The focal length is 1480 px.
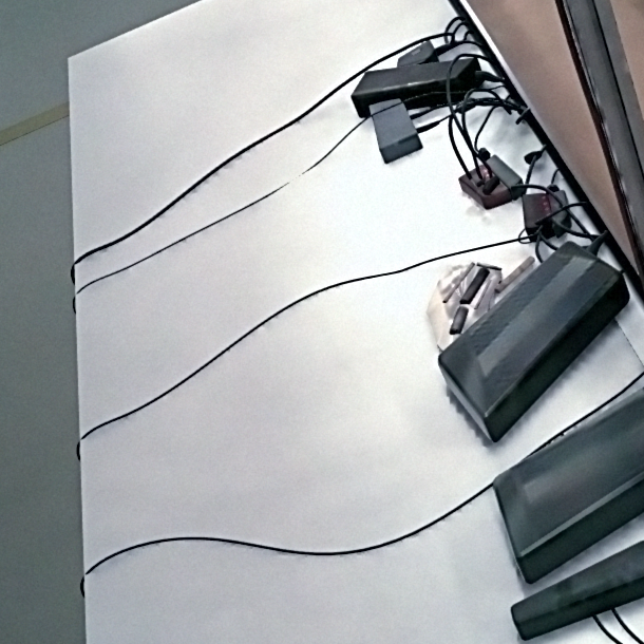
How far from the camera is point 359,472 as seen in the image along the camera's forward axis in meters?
1.72

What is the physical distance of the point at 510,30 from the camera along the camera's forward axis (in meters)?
2.42

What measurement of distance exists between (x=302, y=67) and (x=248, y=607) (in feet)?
4.23

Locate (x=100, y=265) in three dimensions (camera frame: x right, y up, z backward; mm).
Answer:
(-348, 89, -2355)

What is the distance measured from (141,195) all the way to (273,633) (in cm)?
109.7

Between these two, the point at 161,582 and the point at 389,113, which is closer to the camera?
the point at 161,582

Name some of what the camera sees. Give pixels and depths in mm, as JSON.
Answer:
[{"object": "power supply", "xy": [573, 294], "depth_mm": 1752}]

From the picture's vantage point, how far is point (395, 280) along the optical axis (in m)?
2.01

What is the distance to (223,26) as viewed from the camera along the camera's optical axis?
9.632ft

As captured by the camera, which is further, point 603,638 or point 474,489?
point 474,489

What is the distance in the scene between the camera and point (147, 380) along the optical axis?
2.05m

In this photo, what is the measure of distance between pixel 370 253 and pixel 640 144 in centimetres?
59.5

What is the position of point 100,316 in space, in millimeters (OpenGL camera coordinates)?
(-330, 9, -2231)

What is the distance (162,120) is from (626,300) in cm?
119.0

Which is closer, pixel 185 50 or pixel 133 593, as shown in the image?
pixel 133 593

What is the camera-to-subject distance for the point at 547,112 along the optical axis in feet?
7.11

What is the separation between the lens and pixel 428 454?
1701 mm

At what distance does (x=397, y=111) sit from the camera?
7.611 feet
